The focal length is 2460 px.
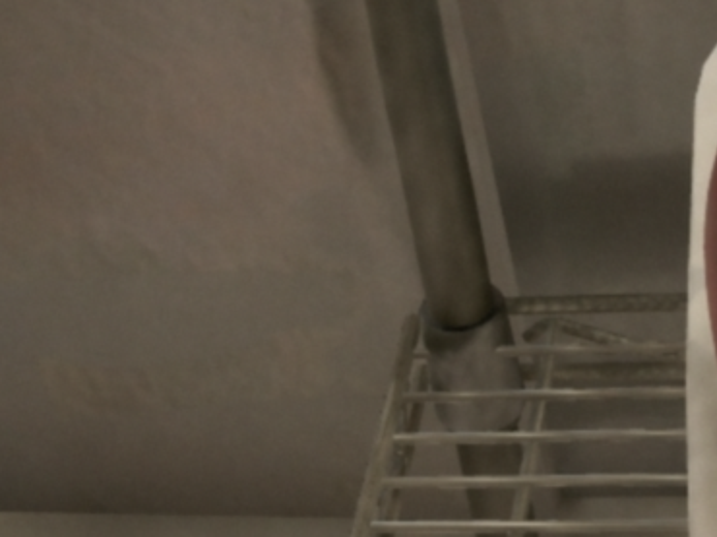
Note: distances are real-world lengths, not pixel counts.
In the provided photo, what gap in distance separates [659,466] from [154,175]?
8.78 inches

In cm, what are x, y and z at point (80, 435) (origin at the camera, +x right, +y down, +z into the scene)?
(-10.8, 6.5, 96.1)

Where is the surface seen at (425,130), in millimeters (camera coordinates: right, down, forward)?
(21, -42, 759)

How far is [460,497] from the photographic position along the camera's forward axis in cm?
94.0

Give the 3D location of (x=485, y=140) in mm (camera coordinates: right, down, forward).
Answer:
(43, -44, 842)

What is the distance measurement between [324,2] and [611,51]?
3.77 inches

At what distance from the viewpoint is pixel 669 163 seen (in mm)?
837

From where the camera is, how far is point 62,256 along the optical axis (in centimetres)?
90.2

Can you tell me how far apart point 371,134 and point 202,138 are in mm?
60

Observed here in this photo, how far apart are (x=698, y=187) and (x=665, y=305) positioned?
0.179m

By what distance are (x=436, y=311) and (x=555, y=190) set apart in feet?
0.244

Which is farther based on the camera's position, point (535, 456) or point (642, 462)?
point (642, 462)

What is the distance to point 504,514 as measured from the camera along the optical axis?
0.862 meters

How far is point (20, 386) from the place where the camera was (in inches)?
37.43

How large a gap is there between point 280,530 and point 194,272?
12.6 cm

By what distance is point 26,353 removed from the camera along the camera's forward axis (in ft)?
3.078

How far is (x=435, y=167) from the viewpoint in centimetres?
76.8

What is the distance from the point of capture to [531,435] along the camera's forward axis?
778 mm

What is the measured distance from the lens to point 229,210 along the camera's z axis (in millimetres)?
870
